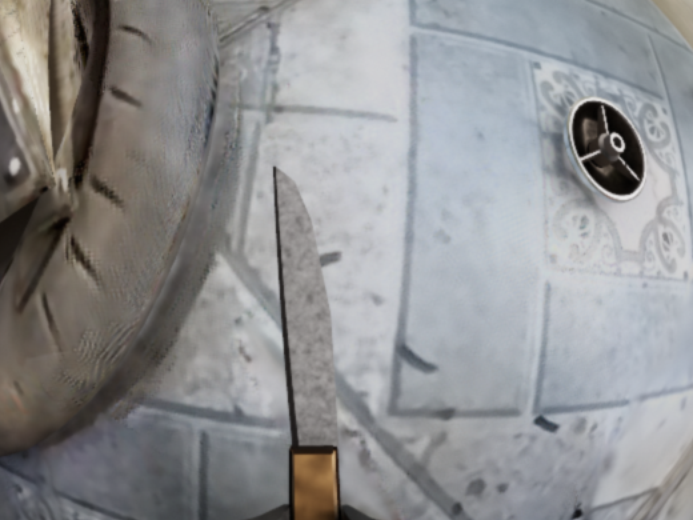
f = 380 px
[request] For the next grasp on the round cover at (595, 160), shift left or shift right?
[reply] Right.
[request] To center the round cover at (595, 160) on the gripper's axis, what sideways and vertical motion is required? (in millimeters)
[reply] Right by 185 mm; up by 175 mm.
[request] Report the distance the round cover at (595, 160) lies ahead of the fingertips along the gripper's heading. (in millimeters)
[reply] 60 mm.
